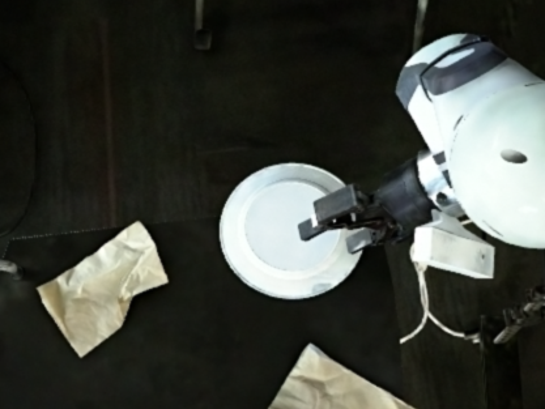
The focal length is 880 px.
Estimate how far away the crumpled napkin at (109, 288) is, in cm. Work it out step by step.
True size ≈ 15.3 cm
Edges: (56, 324), (158, 256)
Size in the image = sqrt((158 - 56)^2 + (324 - 256)^2) = 123 px
Distance = focal length * true size / size in the image = 880 * 15.3 / 123 = 109.5 cm
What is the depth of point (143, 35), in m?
2.12
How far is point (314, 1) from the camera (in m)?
2.15
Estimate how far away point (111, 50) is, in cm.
211.0
